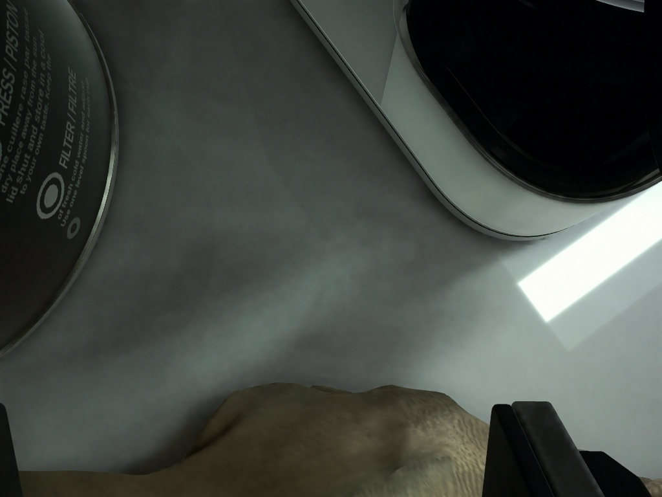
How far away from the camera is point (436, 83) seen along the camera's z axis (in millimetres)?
138

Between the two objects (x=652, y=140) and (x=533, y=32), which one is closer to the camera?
(x=652, y=140)

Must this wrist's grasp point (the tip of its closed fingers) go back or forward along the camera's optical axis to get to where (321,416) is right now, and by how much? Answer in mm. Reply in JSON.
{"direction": "forward", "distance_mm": 57}

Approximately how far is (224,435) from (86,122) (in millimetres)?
91

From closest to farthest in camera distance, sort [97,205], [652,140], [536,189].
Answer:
[652,140]
[536,189]
[97,205]

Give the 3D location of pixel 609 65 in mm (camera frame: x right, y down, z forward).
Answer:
(66, -43, 143)

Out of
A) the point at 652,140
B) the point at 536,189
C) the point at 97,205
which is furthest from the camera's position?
the point at 97,205

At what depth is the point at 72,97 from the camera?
0.507 ft

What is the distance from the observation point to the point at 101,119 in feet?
0.574

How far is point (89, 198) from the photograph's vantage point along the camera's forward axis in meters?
0.171

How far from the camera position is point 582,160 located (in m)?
0.139

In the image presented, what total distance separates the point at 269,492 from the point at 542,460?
0.245 feet

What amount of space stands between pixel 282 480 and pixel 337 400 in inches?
0.91

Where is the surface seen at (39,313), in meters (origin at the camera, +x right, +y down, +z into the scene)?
(-0.084, 0.019, 0.174)

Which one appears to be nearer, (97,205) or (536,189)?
(536,189)

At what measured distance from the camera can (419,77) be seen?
0.459 ft

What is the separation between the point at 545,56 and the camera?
143mm

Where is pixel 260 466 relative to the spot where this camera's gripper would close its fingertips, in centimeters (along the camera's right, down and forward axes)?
(-0.5, 2.0, 4.8)

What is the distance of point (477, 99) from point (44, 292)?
12.6 centimetres

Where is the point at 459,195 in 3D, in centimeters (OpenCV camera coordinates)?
(3.5, -1.4, 16.5)

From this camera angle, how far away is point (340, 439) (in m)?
0.132

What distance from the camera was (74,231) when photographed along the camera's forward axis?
16.7 cm

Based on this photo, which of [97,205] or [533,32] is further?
[97,205]

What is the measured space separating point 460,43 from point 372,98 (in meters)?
0.042

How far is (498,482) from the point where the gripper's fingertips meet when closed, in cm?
3.1

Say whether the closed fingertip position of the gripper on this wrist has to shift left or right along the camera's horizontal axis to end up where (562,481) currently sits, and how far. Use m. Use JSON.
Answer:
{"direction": "right", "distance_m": 0.032}
